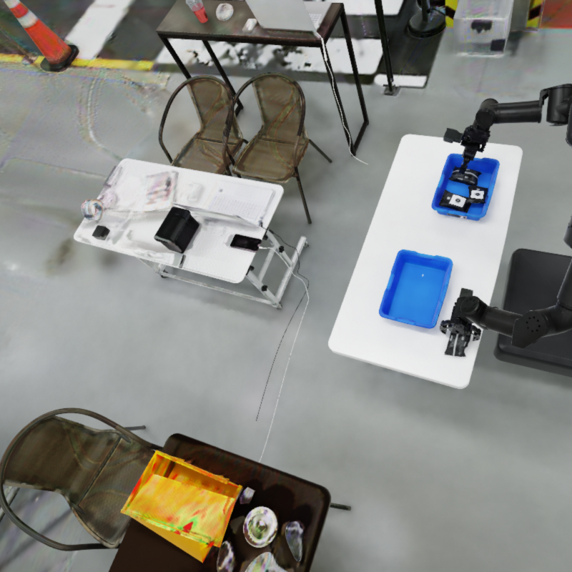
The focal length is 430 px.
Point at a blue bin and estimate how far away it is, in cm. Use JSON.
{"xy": [407, 283], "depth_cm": 187.9}
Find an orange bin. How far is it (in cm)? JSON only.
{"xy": [168, 510], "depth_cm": 157.5}
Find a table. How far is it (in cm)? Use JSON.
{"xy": [201, 249], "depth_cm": 226.4}
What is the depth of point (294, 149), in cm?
257.4
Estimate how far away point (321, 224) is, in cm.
303.7
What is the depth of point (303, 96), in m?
2.580
